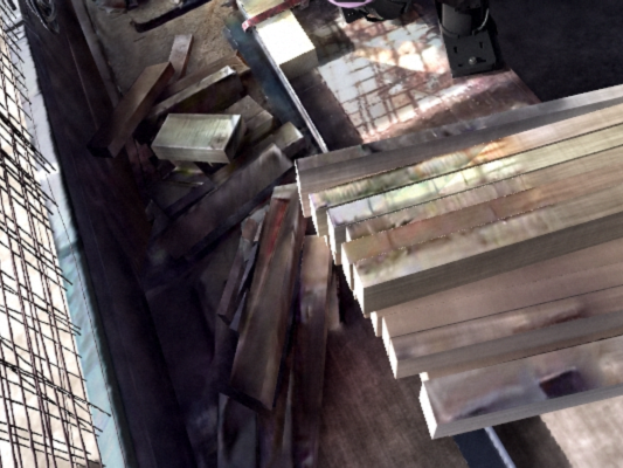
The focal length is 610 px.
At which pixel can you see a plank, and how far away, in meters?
(371, 190), 0.688 meters

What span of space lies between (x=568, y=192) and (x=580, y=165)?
0.146 ft

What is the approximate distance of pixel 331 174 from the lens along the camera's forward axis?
74.5 cm

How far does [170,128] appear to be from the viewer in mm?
964

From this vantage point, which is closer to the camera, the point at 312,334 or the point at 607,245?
the point at 607,245

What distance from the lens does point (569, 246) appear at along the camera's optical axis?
0.672 meters

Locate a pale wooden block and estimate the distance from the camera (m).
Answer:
[295, 62], 1.049 m

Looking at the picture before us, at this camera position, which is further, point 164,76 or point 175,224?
point 164,76

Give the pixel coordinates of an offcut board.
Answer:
(285,217)

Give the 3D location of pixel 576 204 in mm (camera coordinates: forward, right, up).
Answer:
(646, 279, 31)

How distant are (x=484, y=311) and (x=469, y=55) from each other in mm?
483

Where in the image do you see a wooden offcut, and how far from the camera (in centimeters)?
[267, 122], 97.1 centimeters

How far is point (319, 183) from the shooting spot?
75.4cm

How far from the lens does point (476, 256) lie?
62.8cm

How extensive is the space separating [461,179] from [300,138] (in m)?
0.350

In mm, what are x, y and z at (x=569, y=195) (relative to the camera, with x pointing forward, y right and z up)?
(658, 277, 41)

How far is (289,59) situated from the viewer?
1.040m

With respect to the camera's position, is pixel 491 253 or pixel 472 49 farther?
pixel 472 49

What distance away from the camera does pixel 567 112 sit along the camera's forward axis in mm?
747

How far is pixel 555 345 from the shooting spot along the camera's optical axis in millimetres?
690

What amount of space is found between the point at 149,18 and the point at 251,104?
39.9 cm
